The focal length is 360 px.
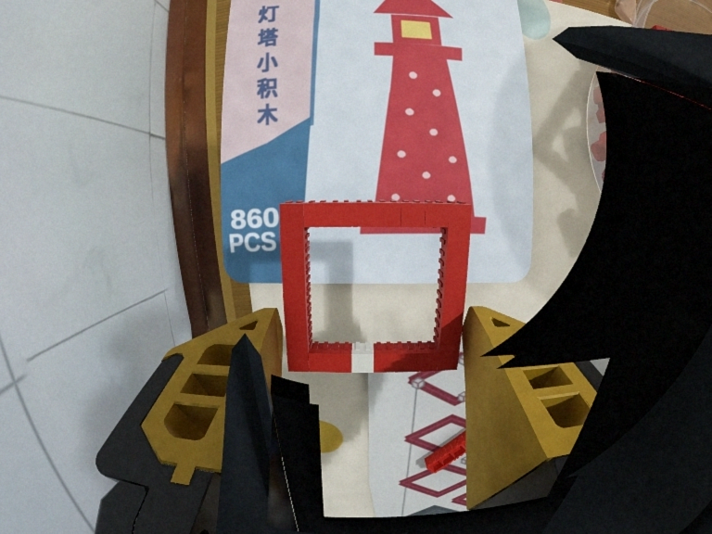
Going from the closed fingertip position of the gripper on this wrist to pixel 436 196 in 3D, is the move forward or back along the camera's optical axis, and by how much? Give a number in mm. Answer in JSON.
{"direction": "forward", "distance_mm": 49}

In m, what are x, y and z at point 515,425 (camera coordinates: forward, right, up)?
(0.067, 0.034, -0.034)

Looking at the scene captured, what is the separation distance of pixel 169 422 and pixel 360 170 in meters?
0.129

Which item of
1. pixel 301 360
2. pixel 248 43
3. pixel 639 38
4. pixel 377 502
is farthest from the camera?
pixel 377 502

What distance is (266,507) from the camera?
0.80 inches

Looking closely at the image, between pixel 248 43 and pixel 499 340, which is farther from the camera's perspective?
pixel 248 43

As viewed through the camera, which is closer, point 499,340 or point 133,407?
point 133,407

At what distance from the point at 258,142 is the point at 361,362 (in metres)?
0.109

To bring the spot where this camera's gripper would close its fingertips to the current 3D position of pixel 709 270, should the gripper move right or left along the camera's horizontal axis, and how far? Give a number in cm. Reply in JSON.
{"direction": "right", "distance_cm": 1.5}

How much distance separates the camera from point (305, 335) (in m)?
0.110

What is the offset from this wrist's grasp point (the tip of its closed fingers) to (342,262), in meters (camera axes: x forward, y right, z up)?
(0.056, -0.012, 0.017)

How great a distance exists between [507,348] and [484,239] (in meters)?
0.160

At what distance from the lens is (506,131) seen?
155mm

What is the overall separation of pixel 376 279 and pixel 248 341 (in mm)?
153

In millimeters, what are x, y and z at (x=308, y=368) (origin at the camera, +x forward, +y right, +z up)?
(113, -15, -33)

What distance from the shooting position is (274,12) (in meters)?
0.142

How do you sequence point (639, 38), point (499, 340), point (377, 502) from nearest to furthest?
point (639, 38), point (499, 340), point (377, 502)

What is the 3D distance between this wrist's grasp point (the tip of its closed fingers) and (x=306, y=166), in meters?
0.082

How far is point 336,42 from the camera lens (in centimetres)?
14.6

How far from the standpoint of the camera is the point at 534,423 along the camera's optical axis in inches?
2.39

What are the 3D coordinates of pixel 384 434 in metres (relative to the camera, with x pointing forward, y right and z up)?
(0.189, 0.016, -0.094)

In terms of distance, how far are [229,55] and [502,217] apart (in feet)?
0.507

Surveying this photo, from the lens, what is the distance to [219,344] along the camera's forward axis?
0.088 metres

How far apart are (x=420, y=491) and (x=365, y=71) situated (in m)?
0.242

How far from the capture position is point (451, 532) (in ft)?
0.070

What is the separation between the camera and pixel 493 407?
0.082 meters

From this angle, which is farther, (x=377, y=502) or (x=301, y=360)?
(x=377, y=502)
